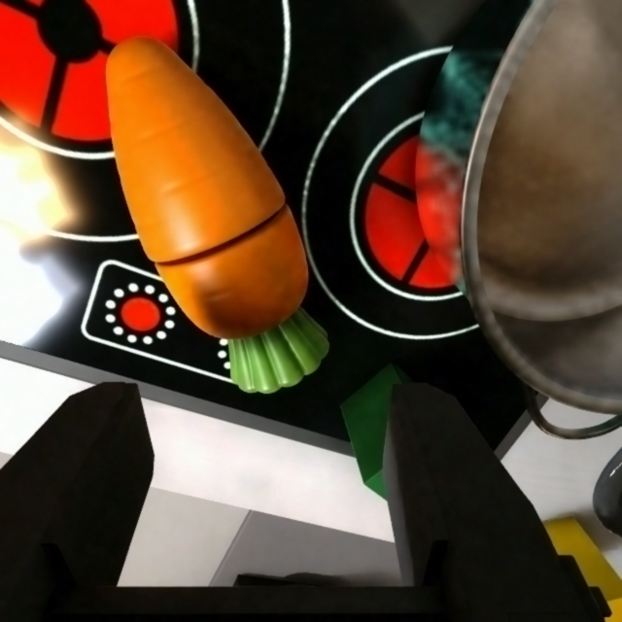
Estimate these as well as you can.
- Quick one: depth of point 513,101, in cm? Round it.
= 13
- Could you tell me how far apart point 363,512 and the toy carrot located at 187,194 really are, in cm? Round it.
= 16
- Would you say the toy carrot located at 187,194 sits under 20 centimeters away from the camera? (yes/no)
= yes
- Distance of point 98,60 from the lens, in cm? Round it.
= 12
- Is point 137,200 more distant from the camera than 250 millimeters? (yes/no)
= no
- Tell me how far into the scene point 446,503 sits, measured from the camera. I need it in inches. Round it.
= 3
